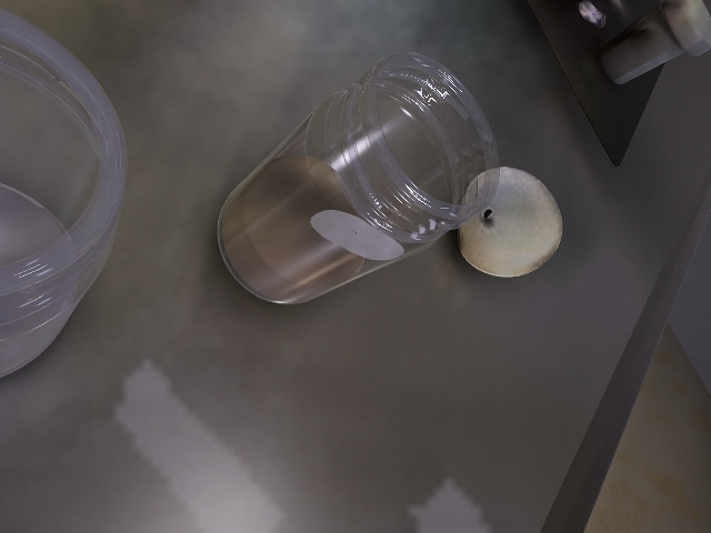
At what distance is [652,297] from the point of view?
0.372 meters

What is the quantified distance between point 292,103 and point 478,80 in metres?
0.148

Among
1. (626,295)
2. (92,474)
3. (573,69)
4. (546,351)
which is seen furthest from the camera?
(573,69)

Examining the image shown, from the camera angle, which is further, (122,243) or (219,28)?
(219,28)

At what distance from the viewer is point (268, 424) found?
0.573 ft

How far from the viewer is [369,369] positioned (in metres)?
0.206

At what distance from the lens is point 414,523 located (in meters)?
0.198

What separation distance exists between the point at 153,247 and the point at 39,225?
43 millimetres

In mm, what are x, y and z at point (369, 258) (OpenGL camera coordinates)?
(4, 2, -138)

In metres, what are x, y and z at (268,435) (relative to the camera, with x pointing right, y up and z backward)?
(-0.030, -0.059, -0.173)

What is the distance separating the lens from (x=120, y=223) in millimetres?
164

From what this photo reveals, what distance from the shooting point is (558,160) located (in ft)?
1.138

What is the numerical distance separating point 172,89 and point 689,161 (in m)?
0.513

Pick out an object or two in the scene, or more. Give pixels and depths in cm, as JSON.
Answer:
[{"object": "whitish-grey cylinder", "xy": [636, 42], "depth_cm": 41.1}]

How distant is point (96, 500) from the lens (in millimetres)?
140

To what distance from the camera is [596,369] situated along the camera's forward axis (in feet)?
0.993

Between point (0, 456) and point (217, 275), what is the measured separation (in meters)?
0.079

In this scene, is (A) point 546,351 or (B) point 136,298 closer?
(B) point 136,298
